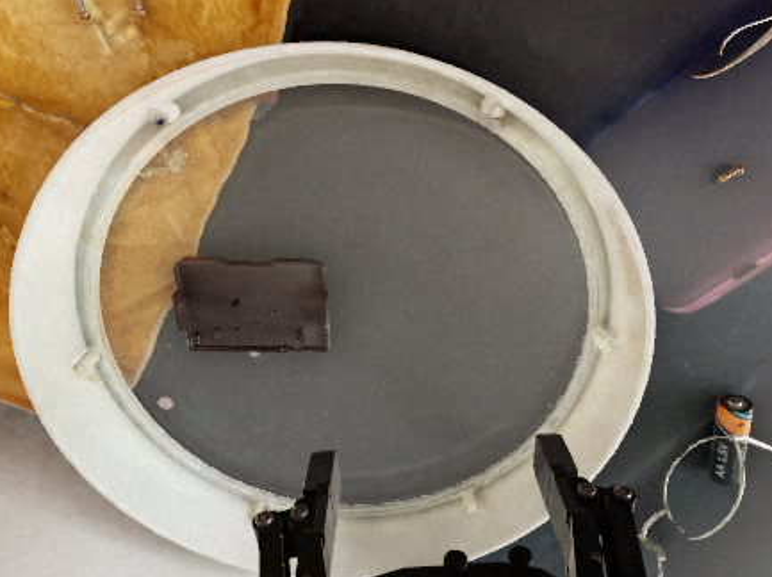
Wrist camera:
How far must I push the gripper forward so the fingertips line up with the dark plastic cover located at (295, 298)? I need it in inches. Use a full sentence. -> The axial distance from the jaws to the dark plastic cover located at (295, 298) is 1.9 in.
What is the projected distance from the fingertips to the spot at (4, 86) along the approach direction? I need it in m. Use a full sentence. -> For the fingertips to be even with the spot at (4, 86), the arm must advance 0.057 m.
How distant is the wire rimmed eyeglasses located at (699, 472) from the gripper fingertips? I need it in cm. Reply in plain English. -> Straight-line range from the fingertips to the wire rimmed eyeglasses located at (699, 472): 14.6 cm.
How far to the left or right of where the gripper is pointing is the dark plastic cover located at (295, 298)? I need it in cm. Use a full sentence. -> Taken left-right from the claw, the dark plastic cover located at (295, 298) is located 5.2 cm to the left.
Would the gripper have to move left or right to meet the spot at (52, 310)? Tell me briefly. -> Measured against the claw, the spot at (52, 310) lies left.
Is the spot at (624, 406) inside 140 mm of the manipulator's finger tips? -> Yep
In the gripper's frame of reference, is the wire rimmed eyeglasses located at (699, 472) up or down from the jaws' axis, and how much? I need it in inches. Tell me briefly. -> It's 2.1 in down.
